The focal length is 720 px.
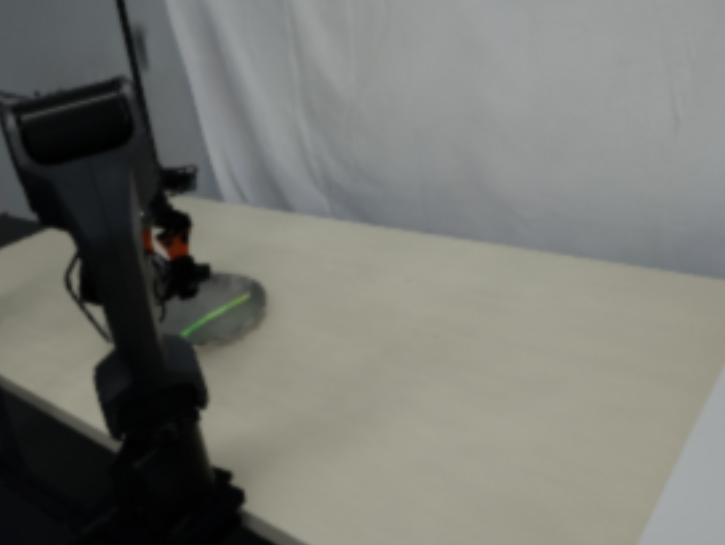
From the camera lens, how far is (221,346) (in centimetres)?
104.9

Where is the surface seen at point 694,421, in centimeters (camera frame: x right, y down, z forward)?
(34.5, 15.4, 81.9)

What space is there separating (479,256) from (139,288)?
2.616 feet

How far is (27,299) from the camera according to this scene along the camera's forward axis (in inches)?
50.11

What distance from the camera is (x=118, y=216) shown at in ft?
1.595

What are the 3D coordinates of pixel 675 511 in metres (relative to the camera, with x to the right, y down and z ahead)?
(0.271, 0.208, 0.688)

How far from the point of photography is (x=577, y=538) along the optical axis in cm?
68.7

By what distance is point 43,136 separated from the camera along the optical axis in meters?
0.462

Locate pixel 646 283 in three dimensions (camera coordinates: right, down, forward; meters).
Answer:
(0.407, 0.013, 1.105)

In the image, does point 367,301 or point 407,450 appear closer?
point 407,450

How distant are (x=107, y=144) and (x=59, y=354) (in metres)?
0.690

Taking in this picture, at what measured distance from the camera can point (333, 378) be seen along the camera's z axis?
94.9 cm

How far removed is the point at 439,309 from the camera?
1090 millimetres

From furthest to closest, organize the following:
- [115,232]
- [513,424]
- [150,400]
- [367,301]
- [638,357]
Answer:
[367,301] → [638,357] → [513,424] → [150,400] → [115,232]

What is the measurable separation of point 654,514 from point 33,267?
3.952 ft

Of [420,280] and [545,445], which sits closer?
[545,445]

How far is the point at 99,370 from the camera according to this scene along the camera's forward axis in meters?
0.634

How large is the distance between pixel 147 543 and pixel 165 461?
0.265ft

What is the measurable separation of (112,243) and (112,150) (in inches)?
2.60

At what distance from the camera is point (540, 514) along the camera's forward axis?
715mm

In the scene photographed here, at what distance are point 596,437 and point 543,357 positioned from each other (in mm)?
160

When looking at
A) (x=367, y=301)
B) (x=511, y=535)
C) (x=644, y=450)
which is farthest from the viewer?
(x=367, y=301)

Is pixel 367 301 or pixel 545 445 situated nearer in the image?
pixel 545 445
